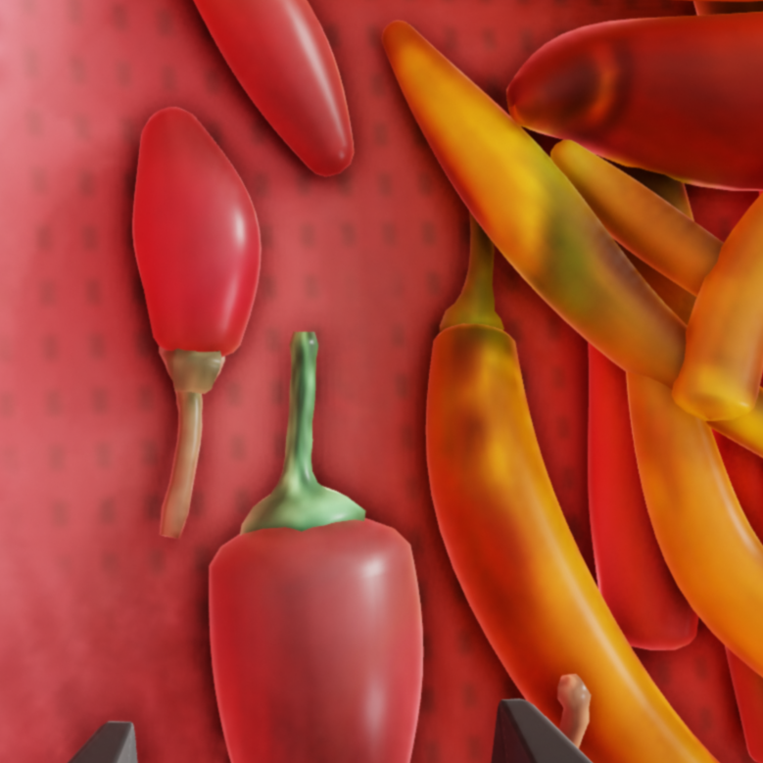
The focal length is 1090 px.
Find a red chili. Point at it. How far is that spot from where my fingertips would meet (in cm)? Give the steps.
Where the fingertips would meet: pixel (314, 754), depth: about 11.4 cm
Red chili: pixel (335, 689), depth: about 11.3 cm
Forward = object depth - fingertip depth = 11.3 - 11.4 = -0.1 cm
Right of the fingertips: about 0.2 cm
Down from the fingertips: about -0.7 cm
Distance = sqrt(forward^2 + right^2 + down^2) = sqrt((-0.1)^2 + 0.2^2 + (-0.7)^2) = 0.7 cm
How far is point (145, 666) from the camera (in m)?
0.132
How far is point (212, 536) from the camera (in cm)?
13.6
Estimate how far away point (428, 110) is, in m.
0.140
